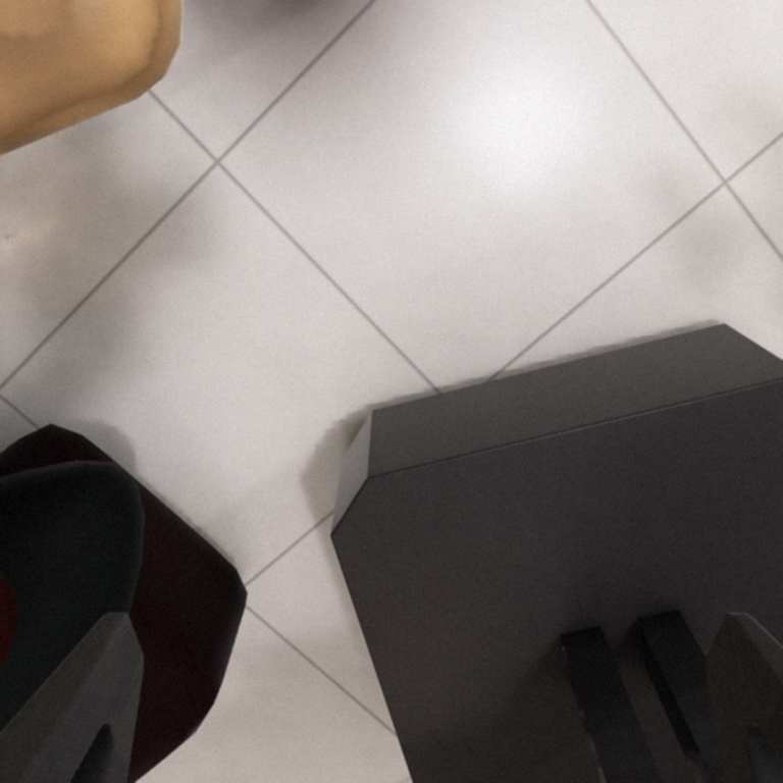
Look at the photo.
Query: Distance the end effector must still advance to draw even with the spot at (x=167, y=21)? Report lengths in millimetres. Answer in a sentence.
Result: The forward offset of the spot at (x=167, y=21) from the gripper's fingertips along the approach axis is 113 millimetres.
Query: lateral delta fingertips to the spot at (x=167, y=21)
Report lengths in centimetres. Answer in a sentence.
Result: For the fingers to line up with the spot at (x=167, y=21), the hand should shift 5.4 centimetres to the left.
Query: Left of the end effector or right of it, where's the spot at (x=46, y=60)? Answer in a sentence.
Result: With the gripper as reference, the spot at (x=46, y=60) sits to the left.
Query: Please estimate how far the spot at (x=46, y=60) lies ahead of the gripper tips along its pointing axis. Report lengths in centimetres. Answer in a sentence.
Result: Along the tool axis, the spot at (x=46, y=60) sits beyond the tool tip by 9.9 centimetres.
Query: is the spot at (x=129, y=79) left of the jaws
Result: Yes
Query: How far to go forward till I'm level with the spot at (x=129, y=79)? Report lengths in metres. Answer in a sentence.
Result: The fingertips would draw even with the spot at (x=129, y=79) after a forward move of 0.106 metres.
